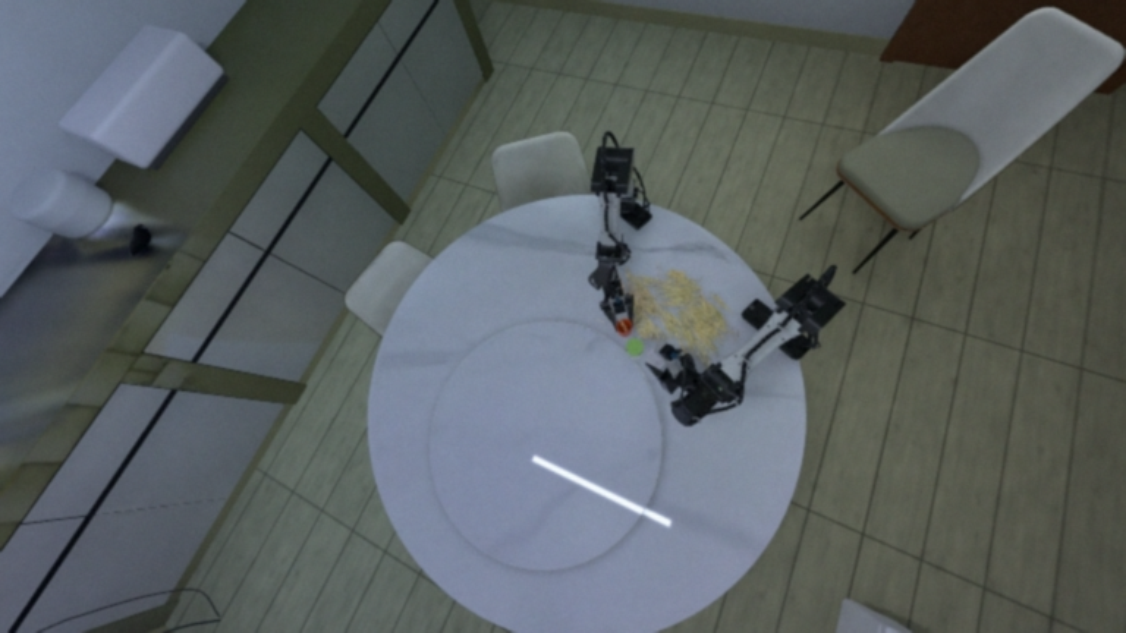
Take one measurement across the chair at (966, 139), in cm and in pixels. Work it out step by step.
Actual span: about 39.5 cm
Endpoints: (929, 91), (995, 177)
Span in pixels = sqrt((995 - 929)^2 + (177 - 91)^2) = 108 px
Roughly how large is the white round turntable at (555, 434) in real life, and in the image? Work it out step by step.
Actual span: about 69.4 cm
Endpoints: (459, 531), (631, 359)
Span in pixels = sqrt((631 - 459)^2 + (531 - 359)^2) = 243 px
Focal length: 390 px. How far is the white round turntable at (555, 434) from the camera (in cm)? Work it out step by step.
Distance = focal length * actual span / span in pixels = 390 * 69.4 / 243 = 111.4 cm
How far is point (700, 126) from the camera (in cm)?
233.4
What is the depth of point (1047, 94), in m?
1.298
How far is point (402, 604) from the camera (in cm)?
179.5
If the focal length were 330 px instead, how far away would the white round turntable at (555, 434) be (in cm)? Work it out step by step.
Distance = focal length * actual span / span in pixels = 330 * 69.4 / 243 = 94.2 cm
